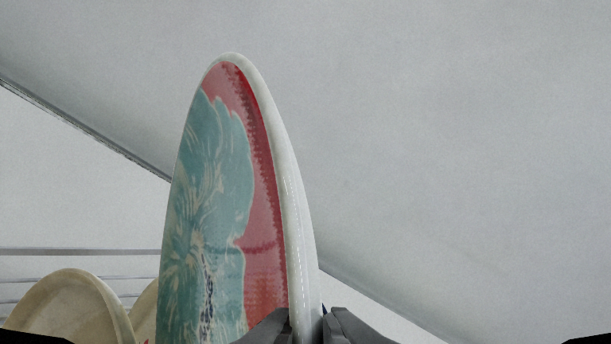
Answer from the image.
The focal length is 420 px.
Q1. Distance of the plate at 262,220 from the lens?
A1. 6.3 inches

Q2. Please determine how far apart pixel 261,324 and the plate at 262,220 are.
A2. 2.9 inches

Q3. Could you estimate how far pixel 36,319 is from the camera?
A3. 12.1 inches

Q4. Please compute the straight-line distance between pixel 36,319 and pixel 180,154.
A4. 7.1 inches

